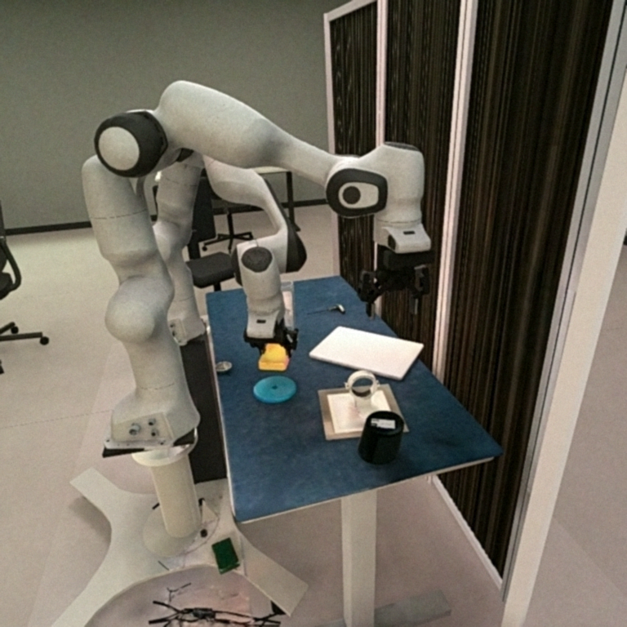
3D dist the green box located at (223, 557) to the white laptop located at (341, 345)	0.78 m
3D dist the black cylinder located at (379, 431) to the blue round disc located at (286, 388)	0.36 m
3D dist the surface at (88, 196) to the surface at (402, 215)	0.58 m
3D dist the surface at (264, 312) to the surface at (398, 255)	0.37 m
